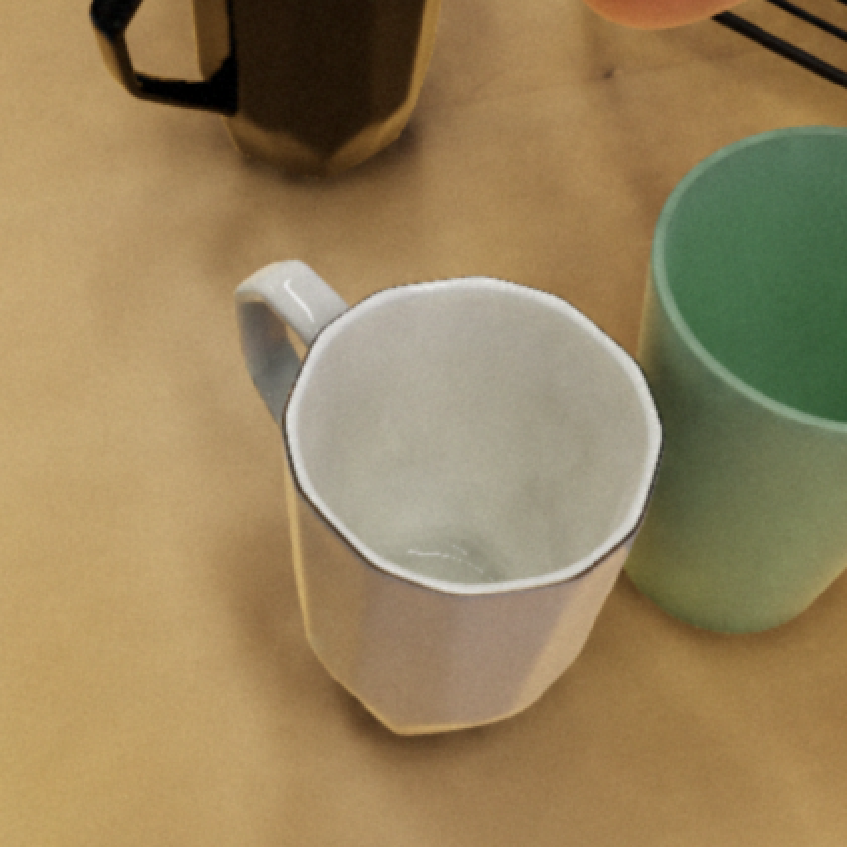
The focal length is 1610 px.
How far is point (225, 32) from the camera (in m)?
0.490
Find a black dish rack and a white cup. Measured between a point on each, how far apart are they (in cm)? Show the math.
Black dish rack: pixel (774, 46), depth ≈ 55.5 cm
White cup: pixel (494, 390), depth ≈ 41.2 cm
Gap across the image ≈ 17.1 cm
Depth gap = 55.5 - 41.2 = 14.3 cm
Straight-line distance = sqrt(gap across the image^2 + depth gap^2) = sqrt(17.1^2 + 14.3^2) = 22.3 cm
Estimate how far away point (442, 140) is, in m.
0.558
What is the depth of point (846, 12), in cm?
58.5
